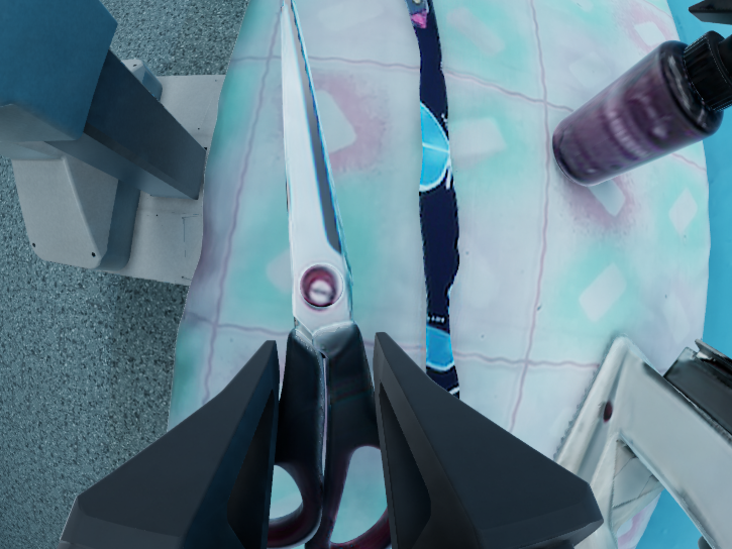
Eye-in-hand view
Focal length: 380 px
Q1. Looking at this photo, is the surface at x=95, y=397 or the purple spray bottle seen at x=612, y=147 farther from where the picture was taken?
A1. The surface at x=95, y=397.

Q2. Which is closer to where the photo was taken from, the surface at x=474, y=118 or the scissors seen at x=322, y=216?
A2. The scissors seen at x=322, y=216.

Q3. Compute the norm of the vector from the surface at x=371, y=247 to the scissors seen at x=322, y=216.
A3. Approximately 3.5 inches.

Q4. What distance is the surface at x=371, y=247 from the camera at?
A4. Approximately 7.6 inches.

Q5. Range to the surface at x=627, y=262?
A5. Approximately 8.1 inches.

Q6. Which sits in front relative to the camera, the surface at x=581, y=44 or the surface at x=304, y=431?
A6. The surface at x=304, y=431.

Q7. Tell me the distance between the camera and the surface at x=662, y=22.
A7. Approximately 8.7 inches.

